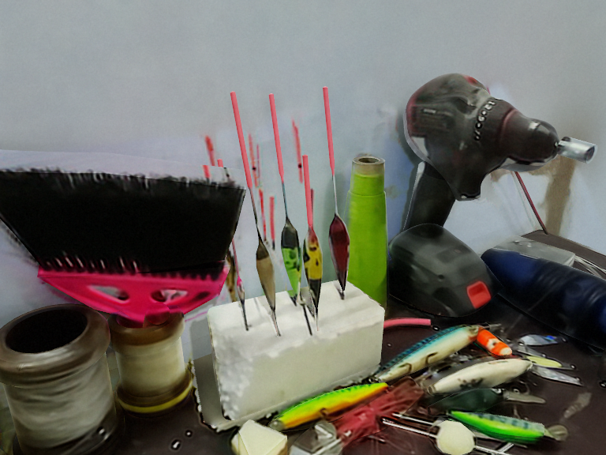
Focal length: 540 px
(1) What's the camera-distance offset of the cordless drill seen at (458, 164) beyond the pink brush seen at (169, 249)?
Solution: 115 millimeters
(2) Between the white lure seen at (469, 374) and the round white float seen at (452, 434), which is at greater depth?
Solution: The white lure
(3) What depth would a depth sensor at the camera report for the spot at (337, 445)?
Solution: 397 millimeters
